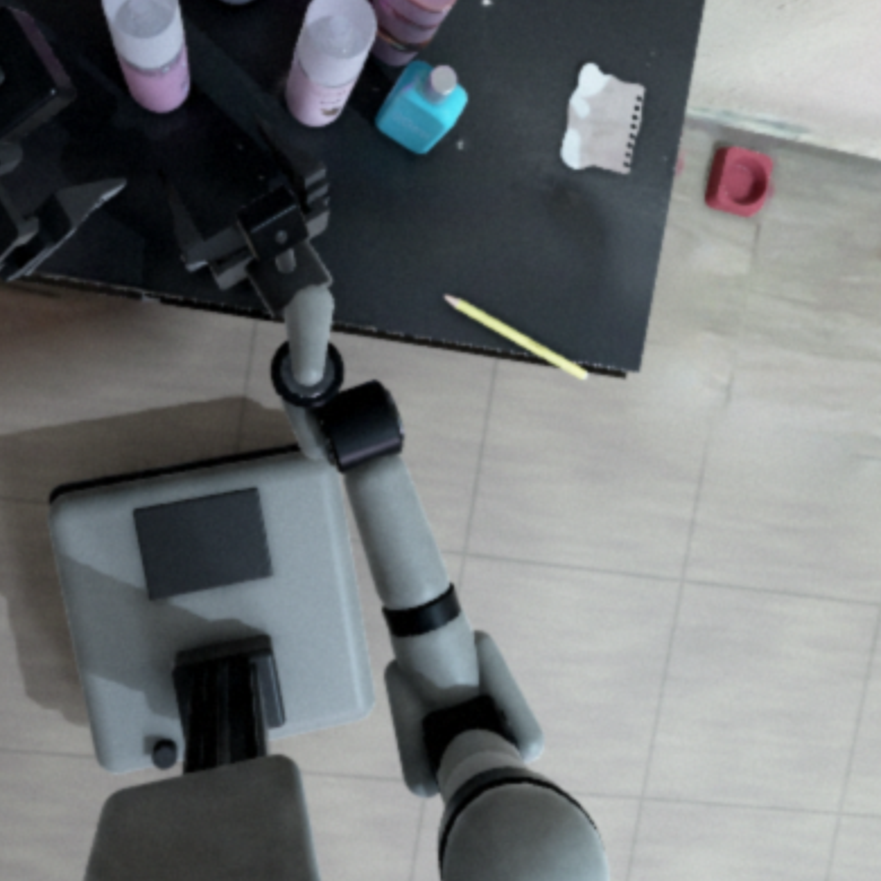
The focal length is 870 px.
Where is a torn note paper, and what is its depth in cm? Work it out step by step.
Pixel: (592, 127)
Edge pixels: (596, 164), (611, 74)
Size in pixels = sqrt((611 - 596)^2 + (164 - 74)^2) = 91 px
Physical size: about 8.3 cm
Depth = focal length * physical size / size in pixels = 870 * 8.3 / 91 = 79.4 cm
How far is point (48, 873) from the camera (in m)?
1.611
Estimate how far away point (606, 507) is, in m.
1.713
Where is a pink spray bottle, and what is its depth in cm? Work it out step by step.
Pixel: (161, 93)
Edge pixels: (126, 83), (187, 69)
Size in pixels = sqrt((187 - 126)^2 + (83 - 69)^2) = 63 px
Physical size: about 5.0 cm
Depth = focal length * physical size / size in pixels = 870 * 5.0 / 63 = 69.0 cm
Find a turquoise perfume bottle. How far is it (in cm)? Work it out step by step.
Pixel: (400, 114)
Edge pixels: (393, 90), (451, 127)
Size in pixels = sqrt((451 - 393)^2 + (127 - 90)^2) = 69 px
Physical size: about 5.4 cm
Depth = focal length * physical size / size in pixels = 870 * 5.4 / 69 = 68.1 cm
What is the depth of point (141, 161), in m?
0.750
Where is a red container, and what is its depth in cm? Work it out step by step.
Pixel: (730, 181)
Edge pixels: (731, 211), (746, 149)
Size in pixels = sqrt((746 - 731)^2 + (211 - 149)^2) = 64 px
Physical size: about 12.0 cm
Depth = focal length * physical size / size in pixels = 870 * 12.0 / 64 = 163.1 cm
